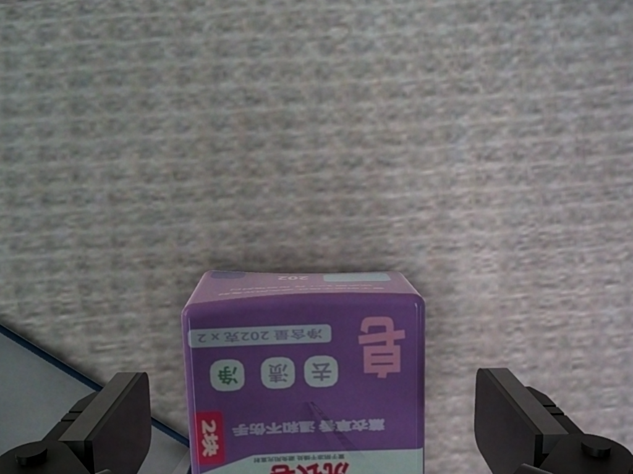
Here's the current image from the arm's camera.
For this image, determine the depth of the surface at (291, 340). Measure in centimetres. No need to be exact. 15 centimetres
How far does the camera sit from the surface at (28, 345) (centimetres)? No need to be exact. 19 centimetres
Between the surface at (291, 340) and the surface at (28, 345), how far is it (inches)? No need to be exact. 4 inches
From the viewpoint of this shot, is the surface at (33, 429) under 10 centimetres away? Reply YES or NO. NO
